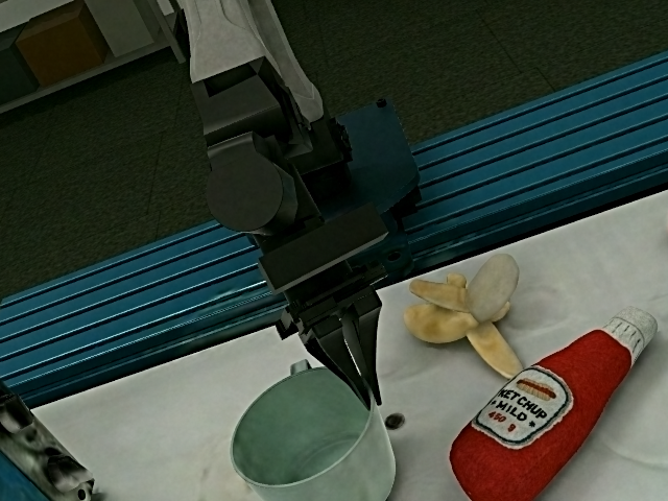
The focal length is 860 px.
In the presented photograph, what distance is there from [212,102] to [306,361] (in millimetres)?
248

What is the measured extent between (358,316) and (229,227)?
0.118 m

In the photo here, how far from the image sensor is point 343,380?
0.723 metres

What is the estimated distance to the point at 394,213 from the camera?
1012mm

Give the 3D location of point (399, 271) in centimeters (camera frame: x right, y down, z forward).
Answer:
(7.3, 2.4, 95.7)

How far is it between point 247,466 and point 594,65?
78.81 inches

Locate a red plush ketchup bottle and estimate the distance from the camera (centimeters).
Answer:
[520,411], 65.4 centimeters

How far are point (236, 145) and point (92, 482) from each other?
422 mm

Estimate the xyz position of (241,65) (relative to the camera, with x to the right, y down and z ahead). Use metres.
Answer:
(-0.074, -0.148, 0.689)

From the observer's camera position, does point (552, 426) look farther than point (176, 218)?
No

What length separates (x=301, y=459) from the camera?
0.785 metres

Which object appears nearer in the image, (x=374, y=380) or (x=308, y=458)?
(x=374, y=380)

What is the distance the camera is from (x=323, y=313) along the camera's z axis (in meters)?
0.634

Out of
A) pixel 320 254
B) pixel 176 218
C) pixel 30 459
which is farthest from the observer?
pixel 176 218

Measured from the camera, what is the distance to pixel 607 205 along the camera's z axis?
40.01 inches

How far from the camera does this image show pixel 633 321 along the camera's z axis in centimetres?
72.2

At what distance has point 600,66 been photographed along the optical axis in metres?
2.401

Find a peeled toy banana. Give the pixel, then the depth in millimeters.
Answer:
(445, 313), 821 millimeters

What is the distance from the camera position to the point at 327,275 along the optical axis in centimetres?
66.4
